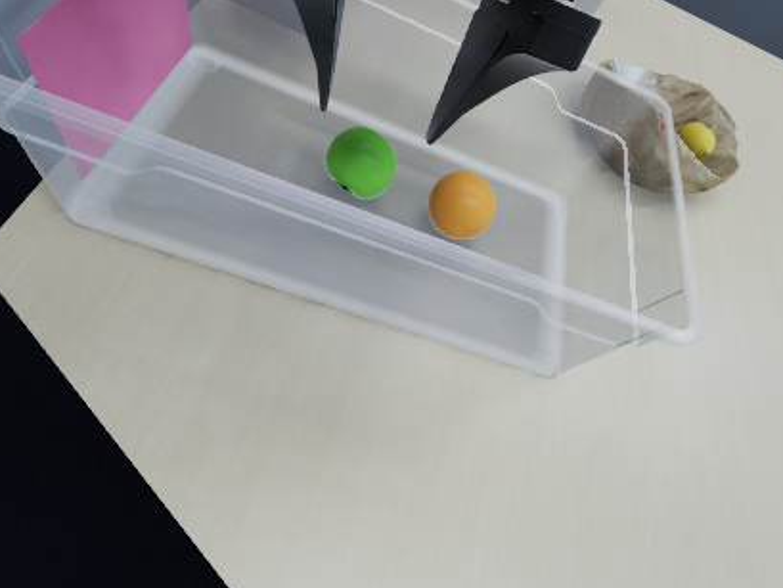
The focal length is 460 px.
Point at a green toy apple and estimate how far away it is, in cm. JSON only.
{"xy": [355, 158], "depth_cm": 27.1}
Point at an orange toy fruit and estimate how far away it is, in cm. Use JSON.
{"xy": [450, 205], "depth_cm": 28.6}
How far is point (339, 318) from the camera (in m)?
0.269
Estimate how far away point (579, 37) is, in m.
0.153
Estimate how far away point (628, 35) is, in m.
0.560
